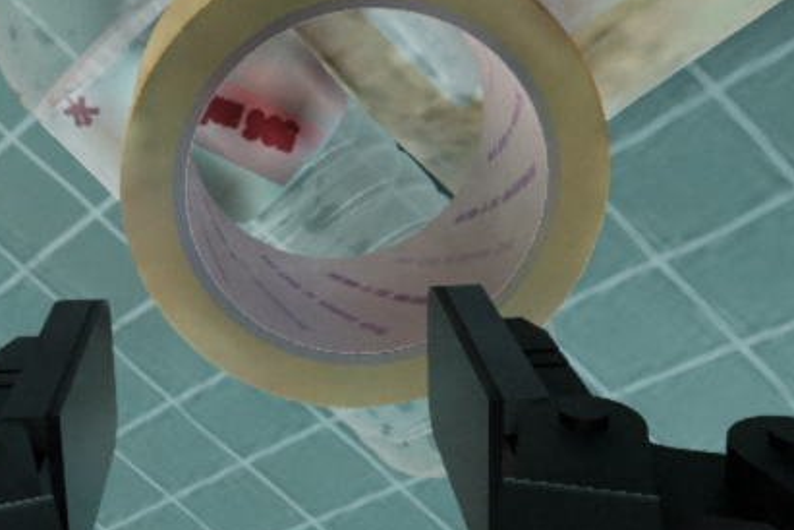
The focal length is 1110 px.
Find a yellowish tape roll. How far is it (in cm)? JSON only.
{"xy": [333, 358], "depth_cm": 22.8}
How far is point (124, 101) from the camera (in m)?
0.263
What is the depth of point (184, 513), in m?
0.459
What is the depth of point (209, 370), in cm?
40.6
